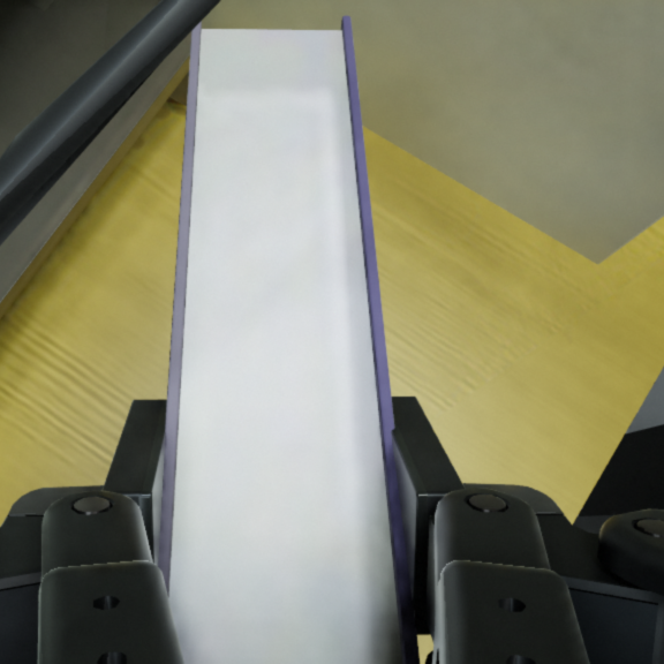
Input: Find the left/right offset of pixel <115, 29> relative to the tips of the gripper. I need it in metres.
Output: 0.070 left
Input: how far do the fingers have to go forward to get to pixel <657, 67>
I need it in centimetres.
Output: 17.6
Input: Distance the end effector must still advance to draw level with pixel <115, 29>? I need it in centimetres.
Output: 36.2
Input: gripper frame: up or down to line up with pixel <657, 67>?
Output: up
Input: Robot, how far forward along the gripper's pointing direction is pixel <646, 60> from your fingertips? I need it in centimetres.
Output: 17.6
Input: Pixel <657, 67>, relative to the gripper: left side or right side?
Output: right
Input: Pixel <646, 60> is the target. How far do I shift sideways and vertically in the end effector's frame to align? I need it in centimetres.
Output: 13.2 right; 7.0 up
